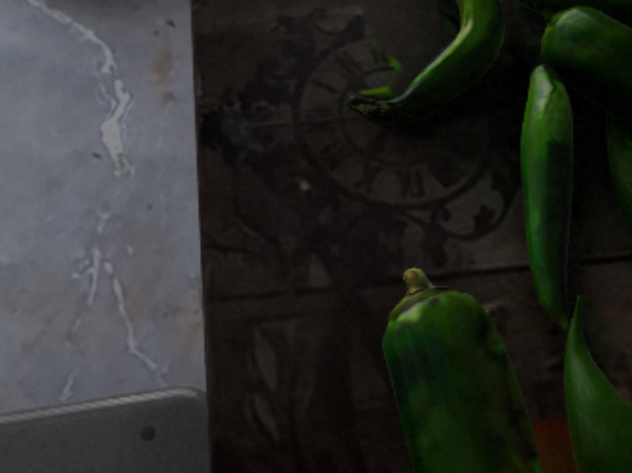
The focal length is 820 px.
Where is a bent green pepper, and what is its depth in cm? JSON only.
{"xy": [479, 31], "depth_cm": 29.8}
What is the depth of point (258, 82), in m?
0.299
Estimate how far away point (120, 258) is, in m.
1.064
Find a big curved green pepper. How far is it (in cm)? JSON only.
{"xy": [621, 57], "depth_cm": 27.5}
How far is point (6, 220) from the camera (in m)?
1.085
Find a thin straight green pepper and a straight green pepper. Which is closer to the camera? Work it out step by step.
Thin straight green pepper: pixel (544, 203), depth ≈ 26.3 cm
Straight green pepper: pixel (470, 383), depth ≈ 19.1 cm
Comparison: 19.1 < 26.3
Closer to the camera: straight green pepper
